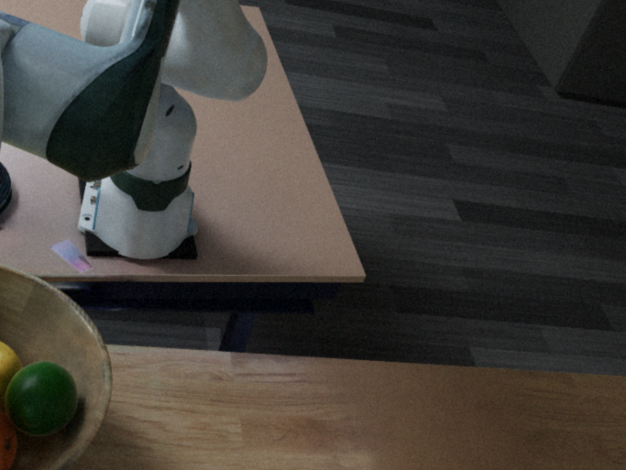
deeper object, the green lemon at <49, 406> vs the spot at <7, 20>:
The green lemon at <49, 406>.
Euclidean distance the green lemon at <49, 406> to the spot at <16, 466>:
3.2 inches.
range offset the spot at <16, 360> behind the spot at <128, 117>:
8.1 inches.
